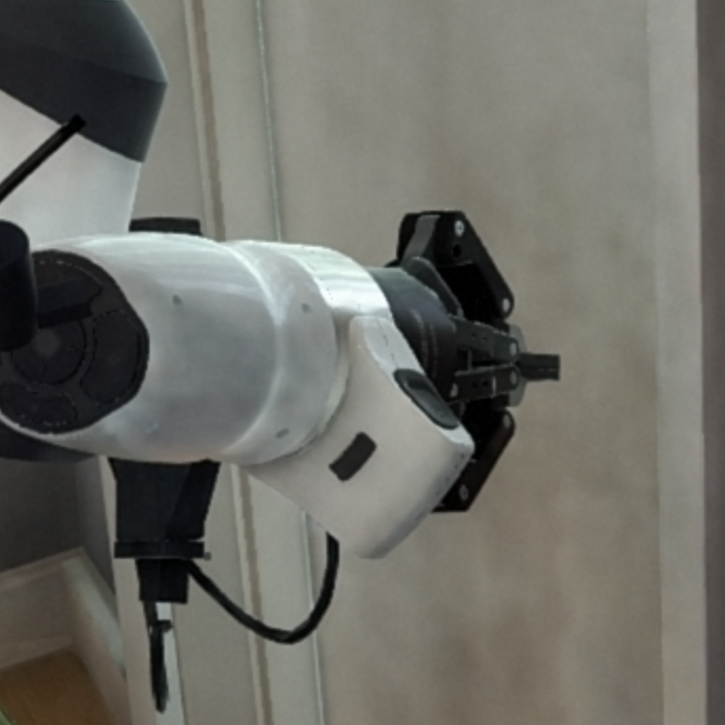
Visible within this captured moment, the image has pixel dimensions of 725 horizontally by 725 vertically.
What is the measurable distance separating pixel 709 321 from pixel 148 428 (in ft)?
0.937

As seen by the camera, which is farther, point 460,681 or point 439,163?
point 460,681

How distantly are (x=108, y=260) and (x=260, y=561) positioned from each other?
1478 mm

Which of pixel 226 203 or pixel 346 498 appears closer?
pixel 346 498

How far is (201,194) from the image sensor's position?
121.99 inches

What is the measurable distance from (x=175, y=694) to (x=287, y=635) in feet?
4.415

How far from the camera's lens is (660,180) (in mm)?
2032

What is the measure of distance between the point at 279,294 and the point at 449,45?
848 mm

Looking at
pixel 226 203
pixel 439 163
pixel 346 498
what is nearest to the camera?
pixel 346 498

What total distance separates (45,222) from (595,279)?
2.649 feet

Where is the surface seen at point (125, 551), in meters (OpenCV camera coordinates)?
(-0.098, 0.078, 2.041)

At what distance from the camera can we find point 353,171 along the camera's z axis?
2.962 metres

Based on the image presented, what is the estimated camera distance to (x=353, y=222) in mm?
2996

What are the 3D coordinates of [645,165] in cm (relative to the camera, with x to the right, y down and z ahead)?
(14.6, -10.2, 255.4)

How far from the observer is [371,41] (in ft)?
9.353

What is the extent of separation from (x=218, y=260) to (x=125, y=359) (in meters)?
0.072

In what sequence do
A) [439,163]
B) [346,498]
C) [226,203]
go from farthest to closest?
[226,203]
[439,163]
[346,498]

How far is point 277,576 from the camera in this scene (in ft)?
10.902

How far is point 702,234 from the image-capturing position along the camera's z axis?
6.548ft

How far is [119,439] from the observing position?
6.069ft

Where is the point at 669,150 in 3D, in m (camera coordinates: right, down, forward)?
(0.124, -0.086, 2.007)

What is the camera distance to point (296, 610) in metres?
3.351
